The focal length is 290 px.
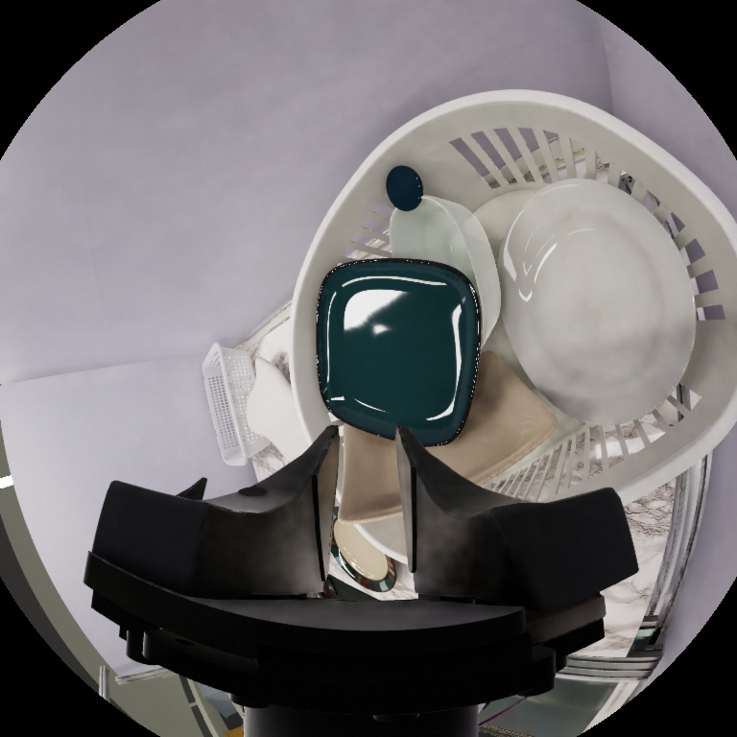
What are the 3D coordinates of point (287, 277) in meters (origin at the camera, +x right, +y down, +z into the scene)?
(-0.154, -0.172, 0.520)

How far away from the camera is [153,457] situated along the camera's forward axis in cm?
75.4

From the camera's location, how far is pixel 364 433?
1.097ft

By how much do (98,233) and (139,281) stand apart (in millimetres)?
149

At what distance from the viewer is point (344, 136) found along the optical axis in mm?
213

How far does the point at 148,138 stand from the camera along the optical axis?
0.13 meters

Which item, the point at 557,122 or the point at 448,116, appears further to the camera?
the point at 448,116

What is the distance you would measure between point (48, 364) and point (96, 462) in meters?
0.35

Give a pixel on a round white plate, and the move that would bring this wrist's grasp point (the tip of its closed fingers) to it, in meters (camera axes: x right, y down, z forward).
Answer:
(602, 252), offset (0.193, -0.120, 0.034)

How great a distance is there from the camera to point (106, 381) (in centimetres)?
68.4

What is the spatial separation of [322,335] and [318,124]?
0.748 ft

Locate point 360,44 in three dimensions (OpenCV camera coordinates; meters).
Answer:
(-0.006, -0.227, 0.112)

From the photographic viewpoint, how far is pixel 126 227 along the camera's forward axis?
0.22 m

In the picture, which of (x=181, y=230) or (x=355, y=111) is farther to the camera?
(x=181, y=230)

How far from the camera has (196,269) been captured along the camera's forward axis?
1.250 feet

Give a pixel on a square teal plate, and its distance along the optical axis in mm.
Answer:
(397, 335), 297 mm

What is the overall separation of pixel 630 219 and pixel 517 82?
0.530ft

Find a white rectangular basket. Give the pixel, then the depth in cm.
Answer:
(242, 447), 68.9 cm

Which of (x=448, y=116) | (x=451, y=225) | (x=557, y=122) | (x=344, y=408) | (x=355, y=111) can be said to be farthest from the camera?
(x=344, y=408)

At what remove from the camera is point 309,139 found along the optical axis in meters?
0.21
